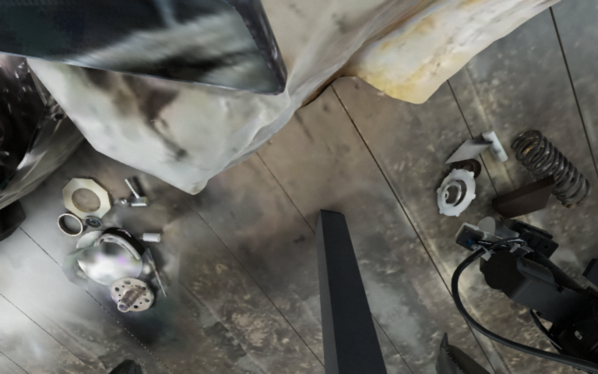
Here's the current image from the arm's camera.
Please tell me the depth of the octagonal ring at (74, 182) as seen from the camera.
It's 639mm away.
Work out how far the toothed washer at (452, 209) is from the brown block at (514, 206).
Around 109mm.
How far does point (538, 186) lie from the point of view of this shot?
That's 571mm.
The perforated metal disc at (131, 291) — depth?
I'd say 731mm.
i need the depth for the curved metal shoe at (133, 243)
Estimated at 676mm.
